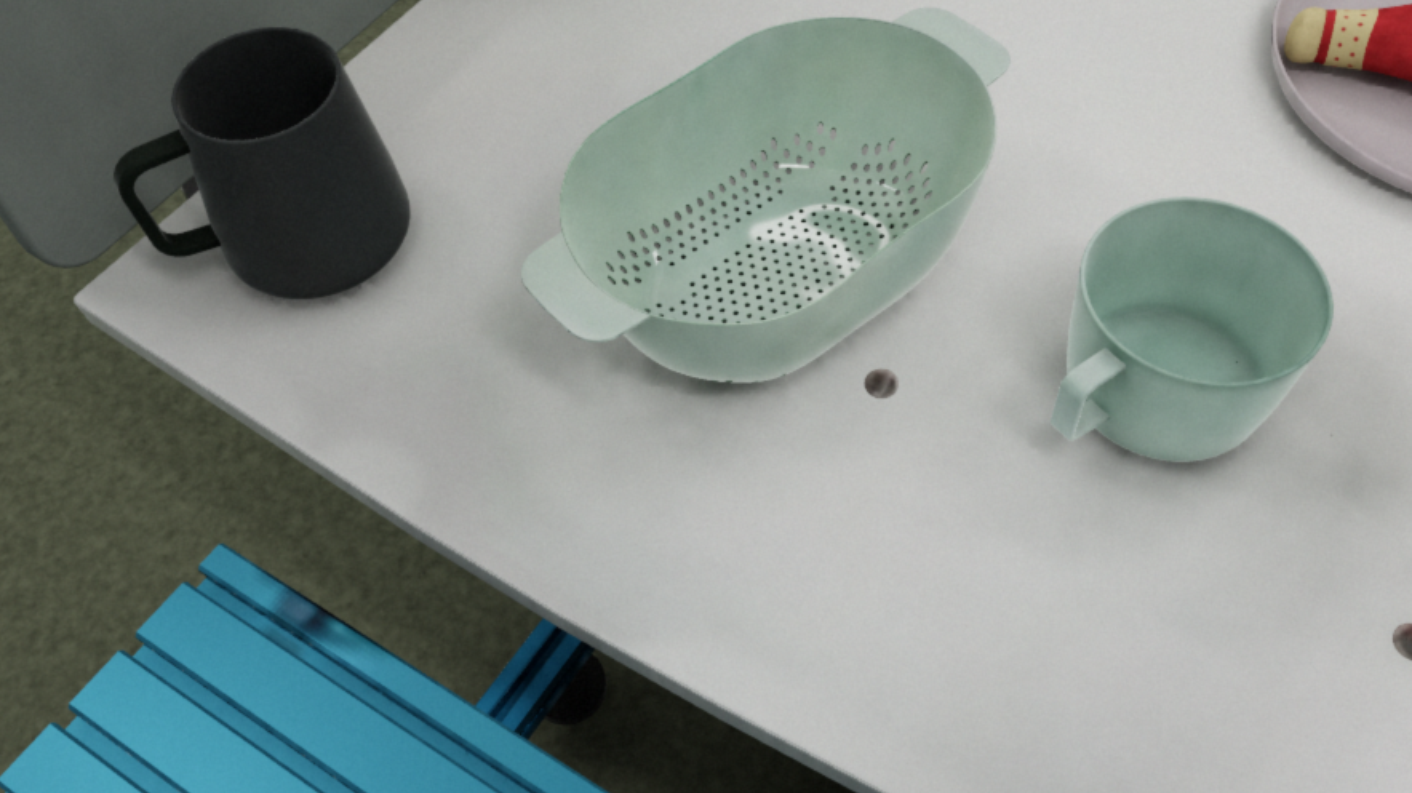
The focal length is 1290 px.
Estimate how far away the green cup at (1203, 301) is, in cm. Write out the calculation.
Actual span: about 14.2 cm
Opposite edges: (1172, 461), (1224, 201)
Apparent span = sqrt((1224 - 1172)^2 + (461 - 201)^2) = 265 px
Depth = focal length * actual span / apparent span = 1290 * 14.2 / 265 = 69.1 cm
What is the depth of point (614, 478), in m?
0.713
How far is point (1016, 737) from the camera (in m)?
0.622
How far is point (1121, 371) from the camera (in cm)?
65.2
